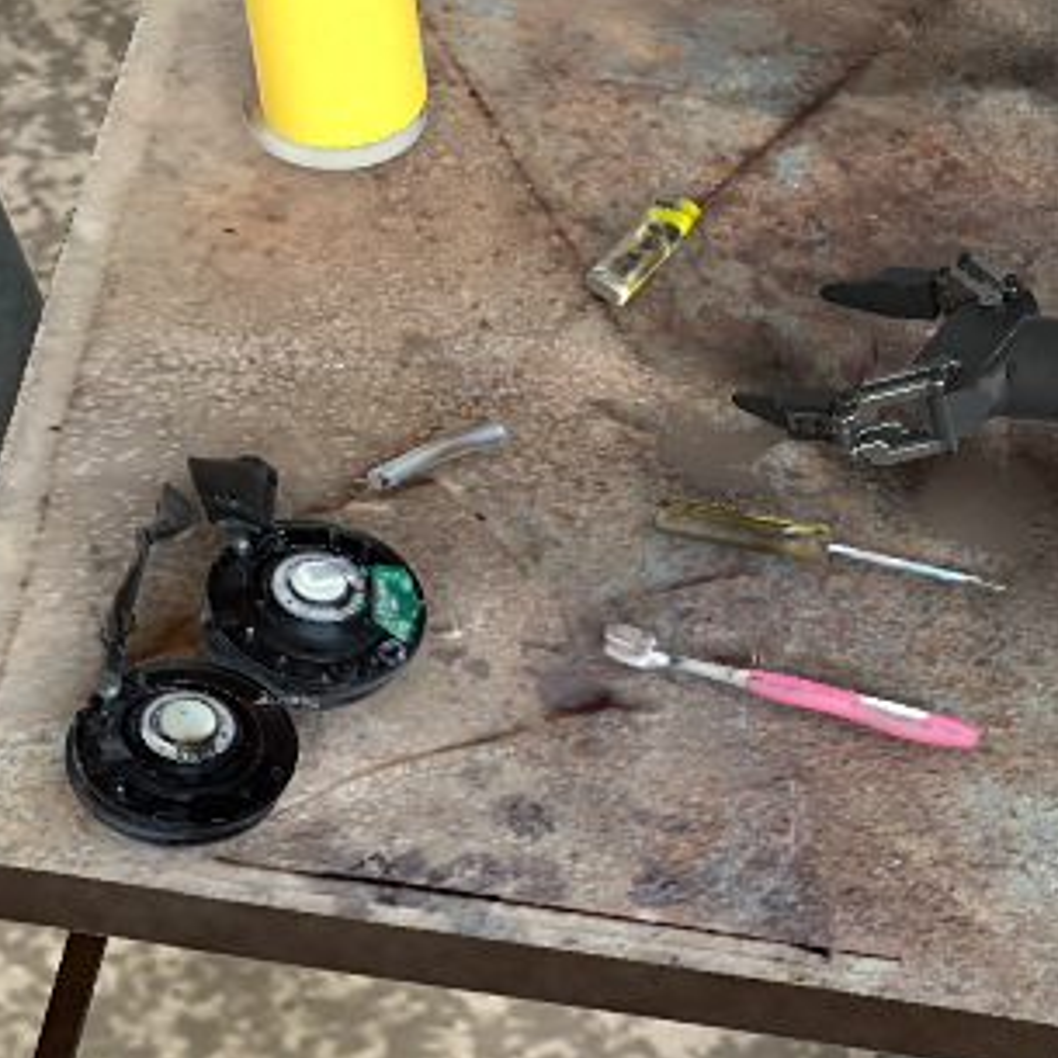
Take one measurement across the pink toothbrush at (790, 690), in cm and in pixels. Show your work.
Physical span ≈ 19.2 cm
Endpoints: (603, 637), (977, 744)
Span in the image = √((977 − 603)² + (744 − 637)²) = 389 px
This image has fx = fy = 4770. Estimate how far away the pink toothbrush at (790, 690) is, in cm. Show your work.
Depth = focal length × physical span ÷ span in the image = 4770 × 19.2 ÷ 389 = 235.4 cm
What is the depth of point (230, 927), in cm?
224.3
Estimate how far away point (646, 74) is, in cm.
268.6
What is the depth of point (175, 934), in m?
2.252
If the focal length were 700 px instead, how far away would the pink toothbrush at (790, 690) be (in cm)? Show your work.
Depth = focal length × physical span ÷ span in the image = 700 × 19.2 ÷ 389 = 34.6 cm
